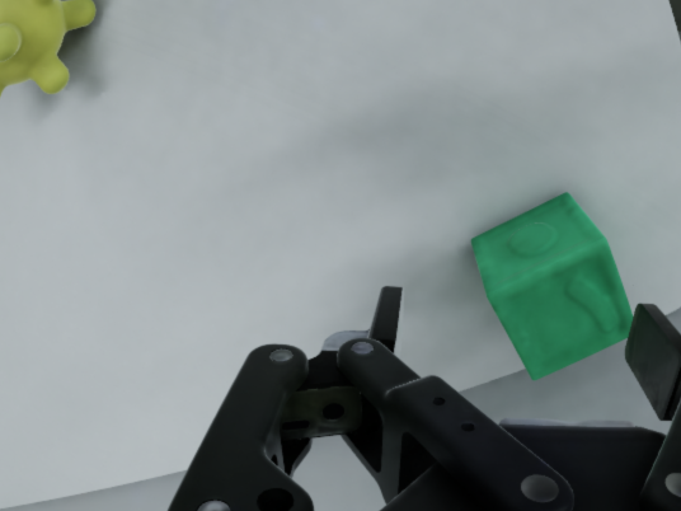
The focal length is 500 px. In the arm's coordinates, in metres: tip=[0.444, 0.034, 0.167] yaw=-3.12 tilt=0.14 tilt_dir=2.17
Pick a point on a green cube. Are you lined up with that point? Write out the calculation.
Green cube: at (558, 286)
Spot straight below the gripper: (482, 215)
Offset right in the image ≈ 0.025 m
Offset up in the image ≈ -0.008 m
Image right, in the arm's axes = (cos(yaw), sin(yaw)) = (cos(-3.12), sin(-3.12)) = (-1.000, -0.022)
Image up, in the arm's axes = (-sin(yaw), cos(yaw)) = (0.022, -1.000)
Move = offset right × image right + offset up × image up = 0.025 × (-1.000, -0.022) + (-0.008) × (0.022, -1.000) = (-0.025, 0.007) m
Target = tip + move = (0.444, 0.034) + (-0.025, 0.007) = (0.419, 0.041) m
Length of the move = √((-0.025)² + 0.007²) = 0.026 m
Lined up (within 0.02 m)? 0.026 ≥ 0.02, so no
